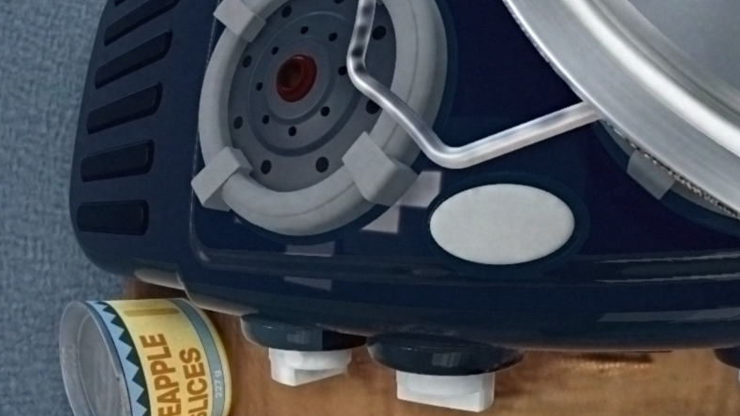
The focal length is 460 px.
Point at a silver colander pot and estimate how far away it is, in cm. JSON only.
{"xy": [494, 141], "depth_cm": 4.8}
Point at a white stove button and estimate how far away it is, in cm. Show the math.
Location: (491, 225)
Edges: (429, 223), (573, 223)
Size in pixels = 573 - 429 = 144 px
Real size ≈ 2.9 cm
Distance = focal length * real size / size in pixels = 460 * 2.9 / 144 = 9.3 cm
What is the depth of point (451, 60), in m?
0.101
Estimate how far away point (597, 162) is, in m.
0.085
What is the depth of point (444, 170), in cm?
9.8
